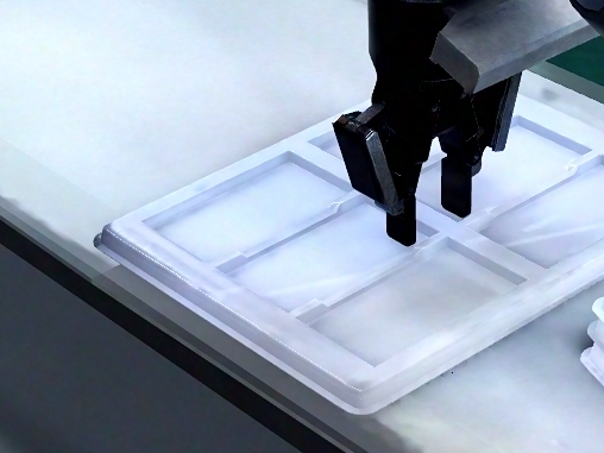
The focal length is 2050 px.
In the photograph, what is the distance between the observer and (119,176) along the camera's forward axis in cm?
140.9

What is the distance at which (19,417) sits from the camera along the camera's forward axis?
56.93 inches

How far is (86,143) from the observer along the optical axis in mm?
1449

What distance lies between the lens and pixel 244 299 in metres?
1.257

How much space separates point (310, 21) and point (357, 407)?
49.4cm

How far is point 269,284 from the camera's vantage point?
1284 mm

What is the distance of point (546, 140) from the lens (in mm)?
1421

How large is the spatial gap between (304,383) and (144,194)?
0.244m

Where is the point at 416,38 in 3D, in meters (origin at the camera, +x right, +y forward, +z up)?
(0.068, 1.221, 0.112)

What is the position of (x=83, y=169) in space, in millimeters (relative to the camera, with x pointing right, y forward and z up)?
(-152, 1419, 40)

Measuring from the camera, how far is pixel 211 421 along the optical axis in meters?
1.436

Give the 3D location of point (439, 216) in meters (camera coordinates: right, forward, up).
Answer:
(0.089, 1.329, 0.006)

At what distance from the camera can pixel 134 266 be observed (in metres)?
1.310

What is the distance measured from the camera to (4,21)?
5.305 feet
